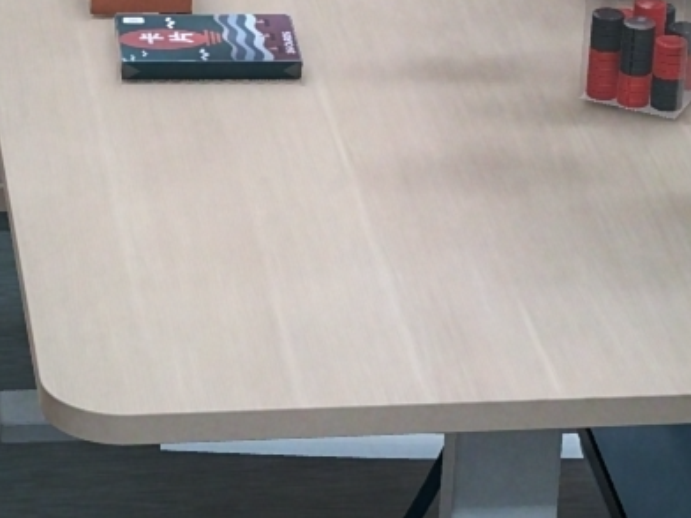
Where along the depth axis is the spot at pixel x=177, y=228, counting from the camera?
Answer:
282 cm.
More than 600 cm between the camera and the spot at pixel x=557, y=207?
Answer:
No.
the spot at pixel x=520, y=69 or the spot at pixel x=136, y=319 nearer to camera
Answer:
The spot at pixel x=136, y=319.
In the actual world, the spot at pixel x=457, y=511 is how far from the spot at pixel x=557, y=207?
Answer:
26 cm.
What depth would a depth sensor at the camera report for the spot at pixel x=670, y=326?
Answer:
271 cm.
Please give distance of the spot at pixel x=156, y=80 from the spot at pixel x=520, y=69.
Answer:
30 cm.
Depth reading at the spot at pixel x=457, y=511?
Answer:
277 cm.
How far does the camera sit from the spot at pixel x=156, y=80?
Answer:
305 cm.
